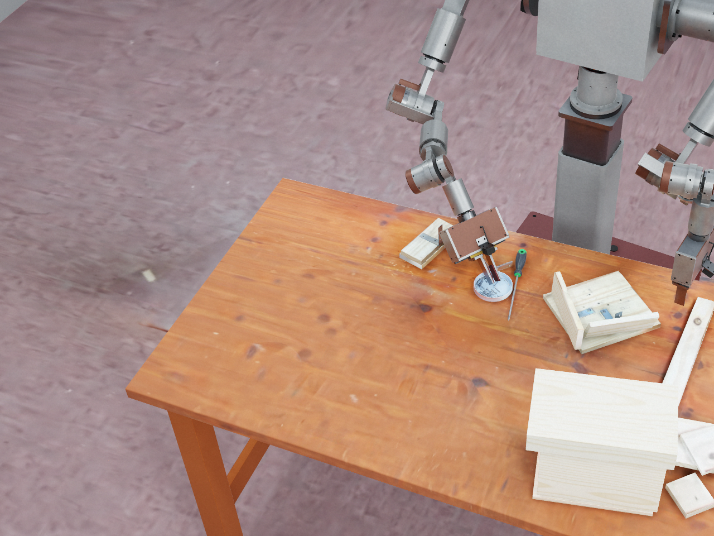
the long pine strip at (698, 318) z-depth: 2.48 meters
point (396, 279) depth (from camera): 2.66 meters
range point (396, 279) to point (207, 347): 0.50 meters
point (654, 482) distance from lens: 2.05 meters
measured distance the large wooden box at (584, 440) to the white screw bowl at (505, 290): 0.66 meters
point (143, 346)–the small pine board at (419, 245) distance: 1.38 meters
the white screw bowl at (505, 290) z-depth: 2.60 meters
